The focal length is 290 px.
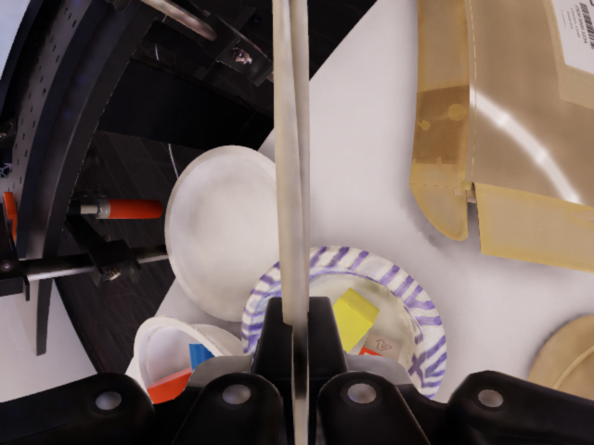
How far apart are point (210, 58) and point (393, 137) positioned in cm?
117.6

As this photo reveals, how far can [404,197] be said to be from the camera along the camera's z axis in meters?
0.20

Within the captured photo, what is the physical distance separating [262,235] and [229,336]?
0.316 ft

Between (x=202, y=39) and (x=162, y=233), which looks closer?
(x=202, y=39)

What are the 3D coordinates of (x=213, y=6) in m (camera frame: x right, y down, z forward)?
(-0.436, -1.133, 1.204)

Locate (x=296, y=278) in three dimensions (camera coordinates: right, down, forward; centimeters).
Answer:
(0.0, 1.1, 5.9)

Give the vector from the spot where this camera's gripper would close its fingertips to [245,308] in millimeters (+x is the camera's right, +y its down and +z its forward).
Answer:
(-39, 35, 130)

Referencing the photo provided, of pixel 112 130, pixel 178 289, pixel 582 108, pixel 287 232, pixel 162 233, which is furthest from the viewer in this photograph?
pixel 162 233

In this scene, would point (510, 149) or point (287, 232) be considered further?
point (510, 149)

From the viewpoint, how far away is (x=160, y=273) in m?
1.39

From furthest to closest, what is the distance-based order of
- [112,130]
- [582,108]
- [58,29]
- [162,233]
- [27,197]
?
[162,233], [112,130], [27,197], [58,29], [582,108]

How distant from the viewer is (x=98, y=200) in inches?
9.81

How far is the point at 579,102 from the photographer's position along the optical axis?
0.10 m

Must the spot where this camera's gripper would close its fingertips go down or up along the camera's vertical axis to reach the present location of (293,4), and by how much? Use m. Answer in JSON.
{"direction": "up", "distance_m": 0.080}

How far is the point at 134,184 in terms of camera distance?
1.46 meters

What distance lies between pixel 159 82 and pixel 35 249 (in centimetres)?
18.4

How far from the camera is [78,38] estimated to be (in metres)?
0.12

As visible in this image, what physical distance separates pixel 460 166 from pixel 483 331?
124 mm

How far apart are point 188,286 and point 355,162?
0.19 meters

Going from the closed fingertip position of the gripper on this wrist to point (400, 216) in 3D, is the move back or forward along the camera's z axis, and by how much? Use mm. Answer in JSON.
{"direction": "forward", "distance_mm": 117}

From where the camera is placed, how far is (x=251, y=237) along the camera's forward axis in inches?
9.69

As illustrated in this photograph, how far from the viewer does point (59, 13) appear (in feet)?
0.45

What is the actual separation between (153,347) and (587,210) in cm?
36.6

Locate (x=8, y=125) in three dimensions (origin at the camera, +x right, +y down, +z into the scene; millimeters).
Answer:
(-274, -92, 170)

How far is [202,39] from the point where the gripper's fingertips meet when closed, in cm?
15.5

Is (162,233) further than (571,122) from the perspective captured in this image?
Yes

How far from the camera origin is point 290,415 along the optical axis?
4.4 cm
